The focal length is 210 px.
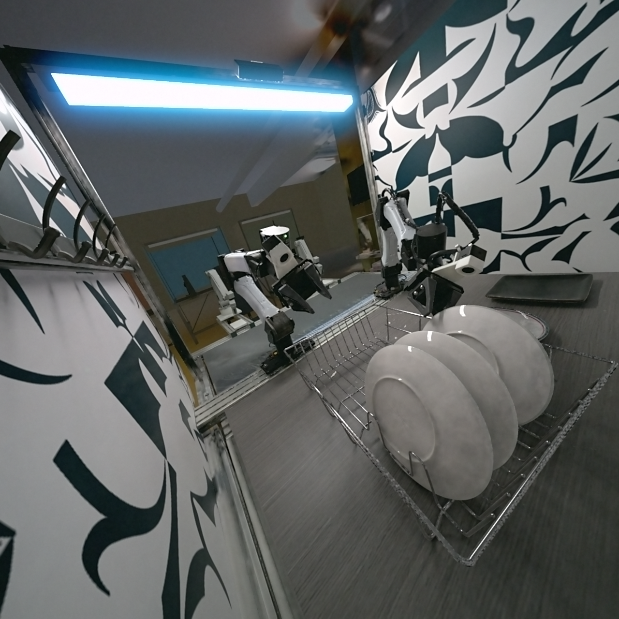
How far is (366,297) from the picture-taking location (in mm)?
1032

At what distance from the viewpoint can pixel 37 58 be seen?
504mm

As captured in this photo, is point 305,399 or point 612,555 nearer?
point 612,555

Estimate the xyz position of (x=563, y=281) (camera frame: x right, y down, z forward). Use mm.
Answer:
(794, -88, 642)

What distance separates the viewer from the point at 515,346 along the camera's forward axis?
11.48 inches

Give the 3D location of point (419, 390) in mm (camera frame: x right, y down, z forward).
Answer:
(142, 104, 265)

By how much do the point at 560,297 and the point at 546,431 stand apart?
48.4 cm

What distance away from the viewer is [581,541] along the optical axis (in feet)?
0.719

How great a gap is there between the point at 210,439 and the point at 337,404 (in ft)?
1.151

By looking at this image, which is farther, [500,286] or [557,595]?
[500,286]

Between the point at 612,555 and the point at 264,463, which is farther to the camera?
the point at 264,463

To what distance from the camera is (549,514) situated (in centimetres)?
24.2

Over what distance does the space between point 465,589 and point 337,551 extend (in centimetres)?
13.8

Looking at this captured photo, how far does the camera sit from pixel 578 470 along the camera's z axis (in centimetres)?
26.7

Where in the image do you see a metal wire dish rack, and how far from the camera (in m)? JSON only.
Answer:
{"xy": [529, 463], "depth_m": 0.208}

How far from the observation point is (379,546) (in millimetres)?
258

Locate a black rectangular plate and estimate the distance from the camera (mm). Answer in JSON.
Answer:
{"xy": [510, 285], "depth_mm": 715}

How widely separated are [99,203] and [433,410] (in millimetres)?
927

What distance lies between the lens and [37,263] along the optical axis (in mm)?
219

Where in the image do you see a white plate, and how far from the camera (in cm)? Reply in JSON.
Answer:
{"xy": [454, 423], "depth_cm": 23.3}
